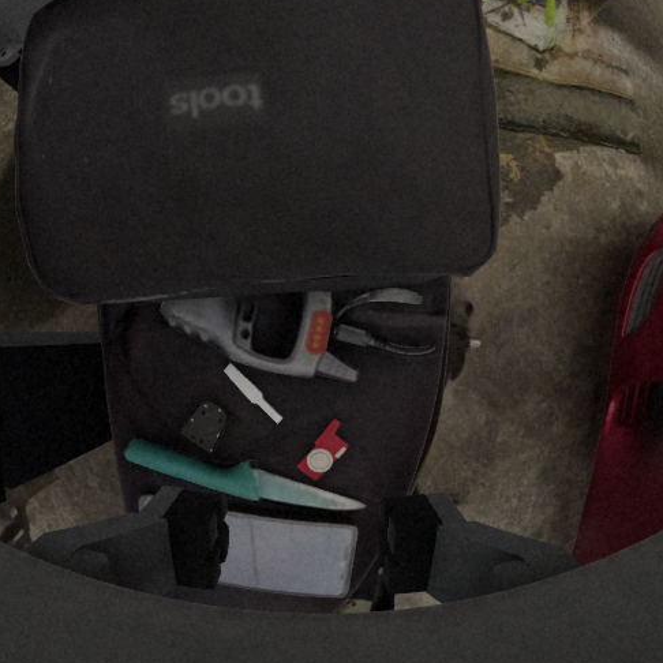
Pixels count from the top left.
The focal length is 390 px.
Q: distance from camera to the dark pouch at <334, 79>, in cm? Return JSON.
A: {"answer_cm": 11.4}
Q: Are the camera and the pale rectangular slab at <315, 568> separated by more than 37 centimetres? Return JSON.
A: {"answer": false}
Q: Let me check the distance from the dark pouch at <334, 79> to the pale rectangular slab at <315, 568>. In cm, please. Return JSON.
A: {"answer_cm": 30.8}
